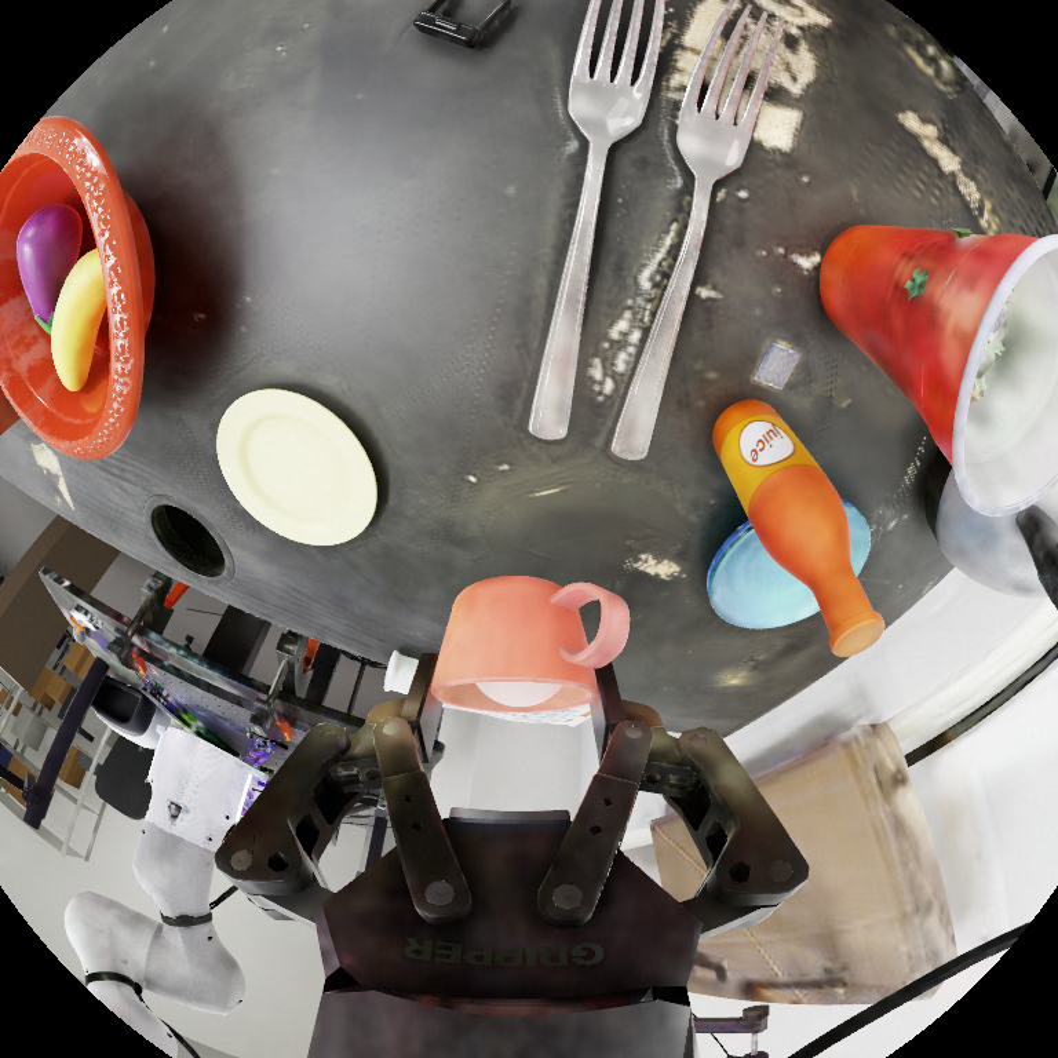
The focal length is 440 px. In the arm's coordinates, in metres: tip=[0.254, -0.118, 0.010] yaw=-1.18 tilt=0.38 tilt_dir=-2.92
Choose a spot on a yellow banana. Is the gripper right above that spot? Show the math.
Yellow banana: at (73, 338)
Going straight down, the gripper lands at: (519, 631)
Error right in the picture ≈ -0.226 m
Error up in the picture ≈ 0.143 m
Picture right, in the arm's axes = (cos(yaw), sin(yaw)) = (cos(-1.18), sin(-1.18)) = (0.381, -0.925)
Picture up, in the arm's axes = (-sin(yaw), cos(yaw)) = (0.925, 0.381)
Move = error right × picture right + error up × picture up = -0.226 × (0.381, -0.925) + 0.143 × (0.925, 0.381) = (0.046, 0.264) m
New position = tip + move = (0.254, -0.118) + (0.046, 0.264) = (0.300, 0.146) m
Distance to move = √(0.046² + 0.264²) = 0.268 m
Lined up (within 0.02 m)? 0.268 ≥ 0.02, so no
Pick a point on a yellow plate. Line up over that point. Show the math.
Yellow plate: at (296, 498)
Going straight down, the gripper lands at: (519, 631)
Error right in the picture ≈ -0.126 m
Error up in the picture ≈ 0.020 m
Picture right, in the arm's axes = (cos(yaw), sin(yaw)) = (cos(-1.18), sin(-1.18)) = (0.381, -0.925)
Picture up, in the arm's axes = (-sin(yaw), cos(yaw)) = (0.925, 0.381)
Move = error right × picture right + error up × picture up = -0.126 × (0.381, -0.925) + 0.020 × (0.925, 0.381) = (-0.030, 0.124) m
New position = tip + move = (0.254, -0.118) + (-0.030, 0.124) = (0.224, 0.006) m
Distance to move = √((-0.030)² + 0.124²) = 0.128 m
Lined up to begin with (within 0.02 m)? 0.128 ≥ 0.02, so no
